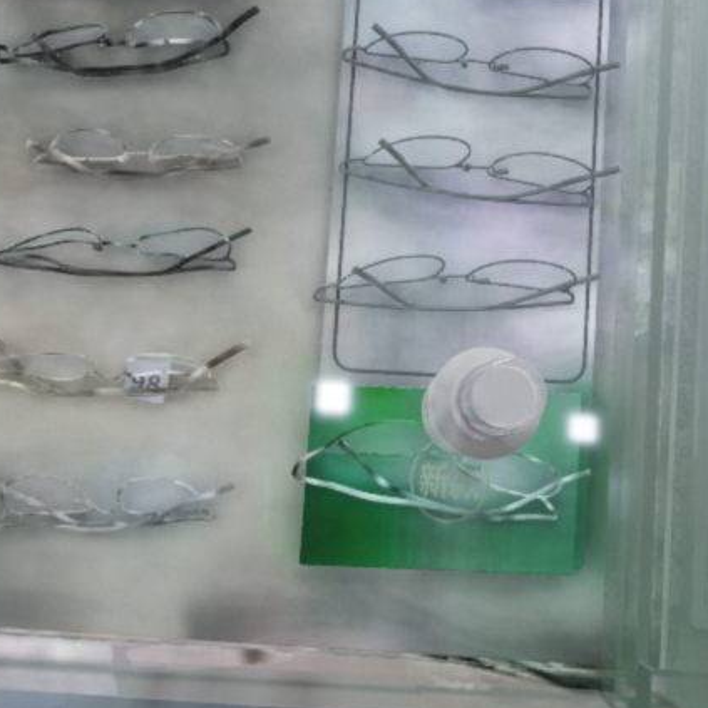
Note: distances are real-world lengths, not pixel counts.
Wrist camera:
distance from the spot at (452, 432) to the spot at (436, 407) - 0.8cm.
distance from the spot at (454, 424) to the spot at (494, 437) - 1.9cm.
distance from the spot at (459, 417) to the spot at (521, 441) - 2.5cm.
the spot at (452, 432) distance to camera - 24.3cm.
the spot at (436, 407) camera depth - 24.6cm.
